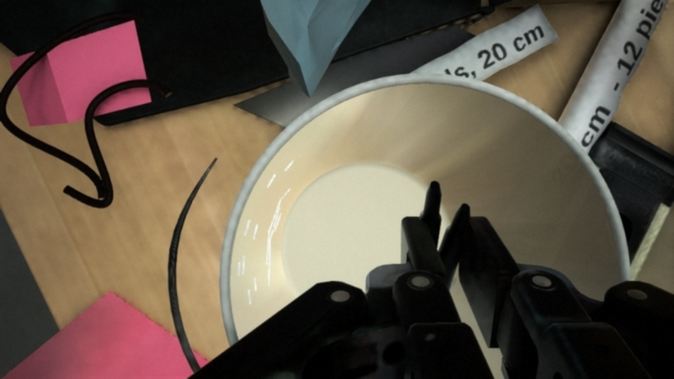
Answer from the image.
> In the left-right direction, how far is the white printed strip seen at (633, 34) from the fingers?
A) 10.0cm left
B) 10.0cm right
B
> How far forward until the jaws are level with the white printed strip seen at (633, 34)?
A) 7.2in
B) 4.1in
B
